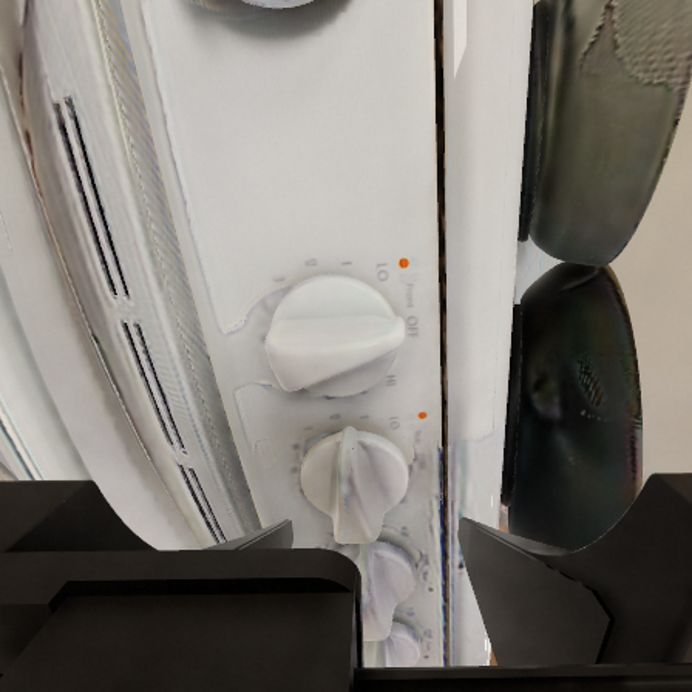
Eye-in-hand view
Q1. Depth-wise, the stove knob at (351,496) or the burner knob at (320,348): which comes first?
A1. burner knob

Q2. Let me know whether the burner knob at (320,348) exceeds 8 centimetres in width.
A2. Nope.

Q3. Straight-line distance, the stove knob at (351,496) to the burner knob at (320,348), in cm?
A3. 6.4

